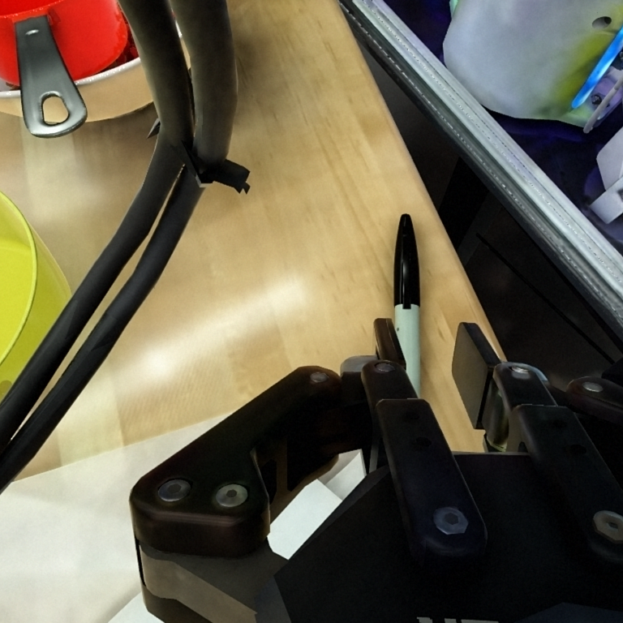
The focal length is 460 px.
- gripper tip distance to pixel [487, 58]: 30.3 centimeters
